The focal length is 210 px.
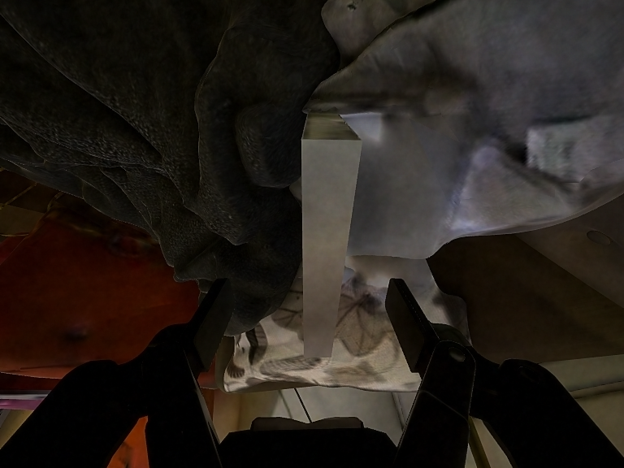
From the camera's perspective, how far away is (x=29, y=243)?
1.545 ft

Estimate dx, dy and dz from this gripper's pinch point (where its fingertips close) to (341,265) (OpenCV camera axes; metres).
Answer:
(0.020, -0.005, 0.007)

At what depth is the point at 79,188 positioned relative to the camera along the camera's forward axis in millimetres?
343

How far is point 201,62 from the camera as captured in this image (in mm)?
187

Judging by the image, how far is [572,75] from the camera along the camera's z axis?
0.313 ft

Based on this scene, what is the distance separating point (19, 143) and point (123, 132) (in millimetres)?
167

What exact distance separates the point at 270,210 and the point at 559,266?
37.2cm

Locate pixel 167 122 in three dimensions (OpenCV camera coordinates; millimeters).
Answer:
(-127, -98, 185)

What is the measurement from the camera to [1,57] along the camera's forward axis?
0.164 m

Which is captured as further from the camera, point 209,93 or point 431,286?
point 431,286

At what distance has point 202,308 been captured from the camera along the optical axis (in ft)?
0.300

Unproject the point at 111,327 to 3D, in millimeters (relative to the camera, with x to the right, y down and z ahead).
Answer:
(-503, 234, 529)

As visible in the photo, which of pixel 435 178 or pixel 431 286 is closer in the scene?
pixel 435 178

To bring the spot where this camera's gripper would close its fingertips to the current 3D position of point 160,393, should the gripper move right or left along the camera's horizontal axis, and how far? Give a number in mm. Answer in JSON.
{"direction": "left", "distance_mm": 42}

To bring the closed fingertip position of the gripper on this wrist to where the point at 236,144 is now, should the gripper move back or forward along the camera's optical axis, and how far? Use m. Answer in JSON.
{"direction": "forward", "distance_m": 0.049}

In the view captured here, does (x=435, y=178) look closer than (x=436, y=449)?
No

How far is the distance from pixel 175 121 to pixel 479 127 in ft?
0.777

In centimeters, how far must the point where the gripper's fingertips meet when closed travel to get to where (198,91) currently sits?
16.3

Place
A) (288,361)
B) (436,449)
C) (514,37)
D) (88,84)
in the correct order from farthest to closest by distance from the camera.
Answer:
(288,361)
(88,84)
(514,37)
(436,449)

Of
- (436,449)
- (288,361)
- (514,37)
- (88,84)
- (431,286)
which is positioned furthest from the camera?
(288,361)

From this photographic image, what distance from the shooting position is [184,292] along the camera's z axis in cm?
69.2

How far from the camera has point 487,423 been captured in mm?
72

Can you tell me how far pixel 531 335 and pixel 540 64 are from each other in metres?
0.307

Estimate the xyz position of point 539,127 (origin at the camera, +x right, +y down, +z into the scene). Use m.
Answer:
(0.126, -0.058, 0.116)

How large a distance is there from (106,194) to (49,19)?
0.238 m

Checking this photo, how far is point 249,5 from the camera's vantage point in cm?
17.0

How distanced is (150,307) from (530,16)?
0.817 m
